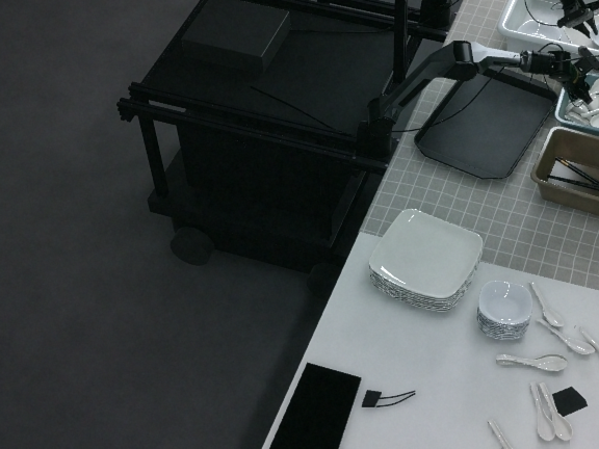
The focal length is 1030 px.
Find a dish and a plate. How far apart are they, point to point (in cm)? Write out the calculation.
Dish: pixel (511, 310), depth ≈ 241.3 cm
Plate: pixel (431, 267), depth ≈ 249.4 cm
Difference across the image ≈ 20.9 cm
Depth difference = 249.4 - 241.3 = 8.1 cm
Total distance = √(difference across the image² + depth difference²) = √(20.9² + 8.1²) = 22.4 cm
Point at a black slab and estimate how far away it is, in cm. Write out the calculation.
Location: (306, 412)
Opposite edges: (288, 404), (347, 423)
Span in pixels = √((347 - 288)² + (423 - 404)²) = 62 px
Actual span ≈ 13.9 cm
Depth = focal length × actual span / span in pixels = 1030 × 13.9 / 62 = 230.9 cm
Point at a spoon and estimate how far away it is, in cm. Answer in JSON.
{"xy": [548, 428], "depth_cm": 228.0}
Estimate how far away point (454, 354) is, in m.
2.409
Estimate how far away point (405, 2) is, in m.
2.850
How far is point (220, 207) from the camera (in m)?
3.355
